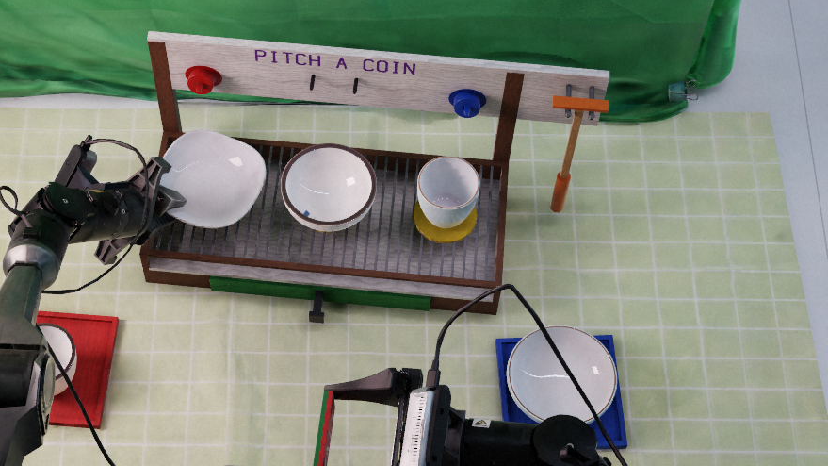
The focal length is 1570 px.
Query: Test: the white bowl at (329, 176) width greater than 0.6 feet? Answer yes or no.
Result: no
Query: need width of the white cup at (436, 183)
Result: Somewhere near 0.2 feet.
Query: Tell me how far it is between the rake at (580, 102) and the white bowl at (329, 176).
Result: Around 1.1 feet.
